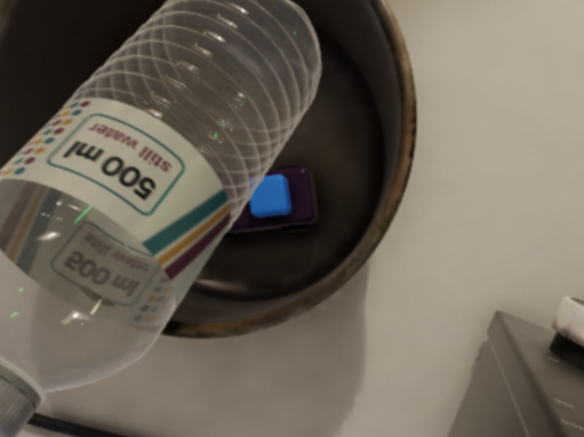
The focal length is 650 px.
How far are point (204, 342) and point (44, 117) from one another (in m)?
0.117

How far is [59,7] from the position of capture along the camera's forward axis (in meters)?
0.277

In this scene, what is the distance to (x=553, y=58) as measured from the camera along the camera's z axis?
1.000 feet

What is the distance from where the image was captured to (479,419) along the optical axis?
0.224 m

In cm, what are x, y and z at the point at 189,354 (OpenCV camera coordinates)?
(-4.8, 6.9, 32.5)

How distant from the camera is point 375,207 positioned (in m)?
0.305

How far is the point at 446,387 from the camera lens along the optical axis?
0.992 feet

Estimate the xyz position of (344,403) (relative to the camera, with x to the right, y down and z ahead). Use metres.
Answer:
(0.026, 0.093, 0.311)

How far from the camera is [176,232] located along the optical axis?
20.7 centimetres

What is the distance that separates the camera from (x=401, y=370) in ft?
1.007

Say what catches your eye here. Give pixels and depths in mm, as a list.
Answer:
- water bottle (140, 155): 208 mm

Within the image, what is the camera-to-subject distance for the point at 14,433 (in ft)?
0.592
